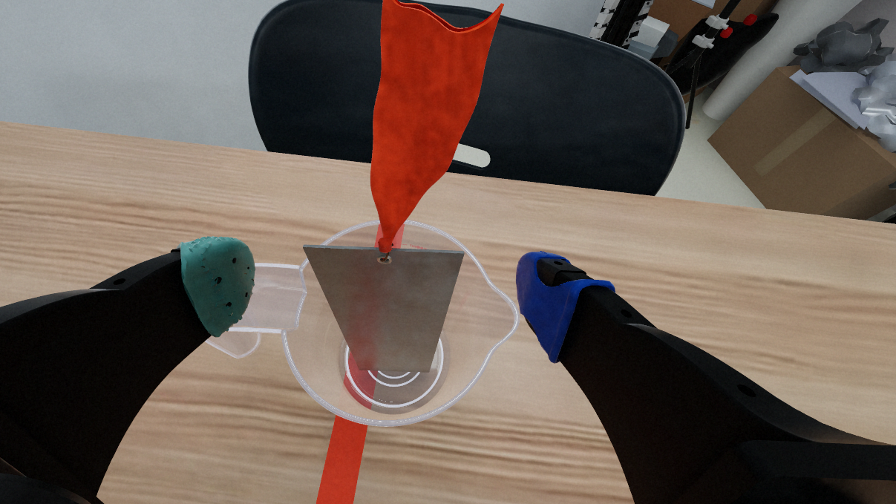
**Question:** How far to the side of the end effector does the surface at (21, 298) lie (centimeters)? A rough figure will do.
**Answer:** About 26 centimeters left.

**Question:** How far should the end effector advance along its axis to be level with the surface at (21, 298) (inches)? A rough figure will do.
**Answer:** 3 inches from the fingertips.

